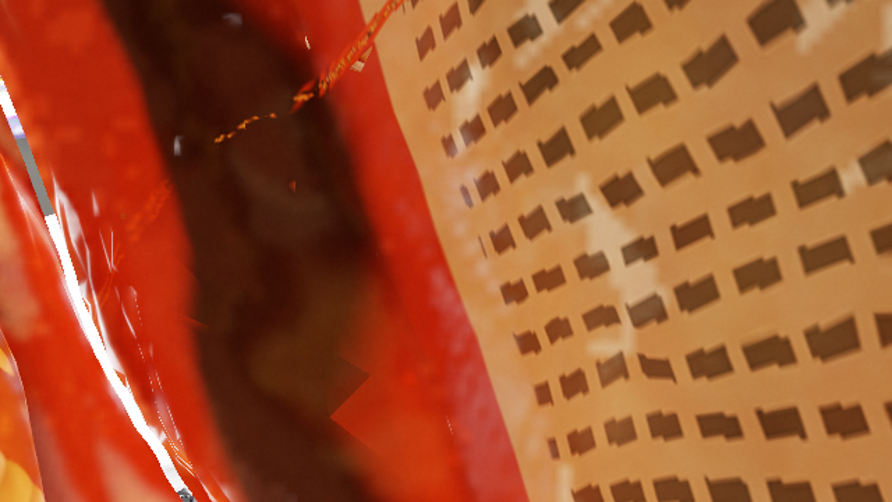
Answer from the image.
How far are the tips of the gripper jaws from the spot at (174, 59)?
A) 1.3 cm
B) 2.4 cm
C) 9.0 cm
D) 4.7 cm
D
Is the spot at (212, 140) less than 5.5 cm from the gripper's fingertips?
A) Yes
B) No
A
